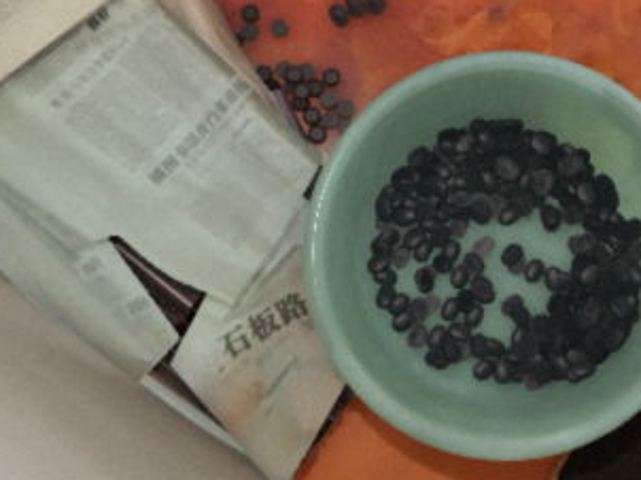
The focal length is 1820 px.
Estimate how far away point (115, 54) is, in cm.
141.8
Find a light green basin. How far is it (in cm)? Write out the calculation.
Pixel: (499, 425)
Edge pixels: (506, 50), (506, 460)
Size in the image = 460 - 50 = 410 px
Real size ≈ 30.8 cm
Depth = focal length * real size / size in the image = 1820 * 30.8 / 410 = 136.7 cm
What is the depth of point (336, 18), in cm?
148.9
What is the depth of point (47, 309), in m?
1.351
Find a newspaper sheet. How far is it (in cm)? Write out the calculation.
Pixel: (192, 183)
Edge pixels: (70, 248), (223, 59)
Size in the image = sqrt((223 - 70)^2 + (248 - 59)^2) = 243 px
Real size ≈ 18.6 cm
Depth = focal length * real size / size in the image = 1820 * 18.6 / 243 = 139.3 cm
